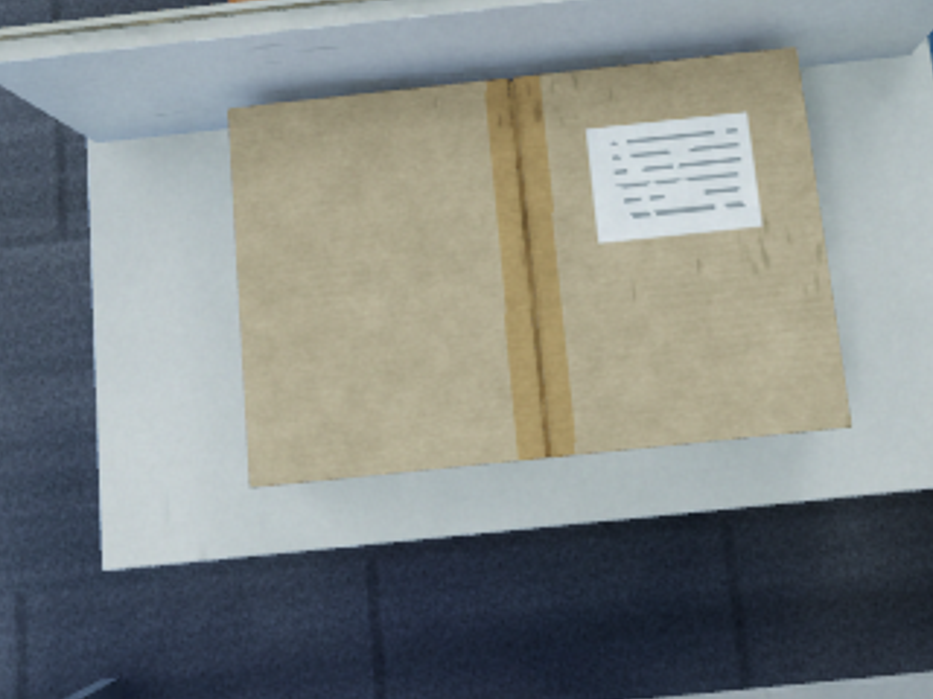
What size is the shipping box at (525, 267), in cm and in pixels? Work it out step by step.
Real size: about 49.8 cm
Endpoints: (239, 296), (824, 237)
Apparent size = sqrt((824 - 239)^2 + (296 - 237)^2) = 588 px
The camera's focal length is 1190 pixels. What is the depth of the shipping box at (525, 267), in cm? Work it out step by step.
Distance = focal length * real size / apparent size = 1190 * 49.8 / 588 = 100.8 cm
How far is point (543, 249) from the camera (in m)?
1.01
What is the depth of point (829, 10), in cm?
101.0
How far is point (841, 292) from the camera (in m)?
1.13
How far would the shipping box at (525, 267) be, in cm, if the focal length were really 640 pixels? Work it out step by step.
Distance = focal length * real size / apparent size = 640 * 49.8 / 588 = 54.2 cm
